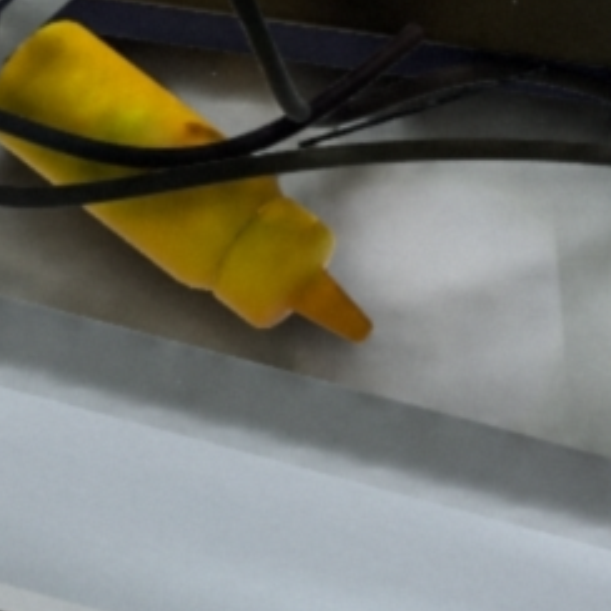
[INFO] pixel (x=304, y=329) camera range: 96.0 cm
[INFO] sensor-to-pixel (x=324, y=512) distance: 84.5 cm
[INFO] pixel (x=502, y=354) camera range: 96.0 cm
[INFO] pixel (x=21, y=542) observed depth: 90.1 cm
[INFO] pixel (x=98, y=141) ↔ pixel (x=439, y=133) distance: 9.9 cm
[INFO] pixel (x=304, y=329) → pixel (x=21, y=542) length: 10.0 cm
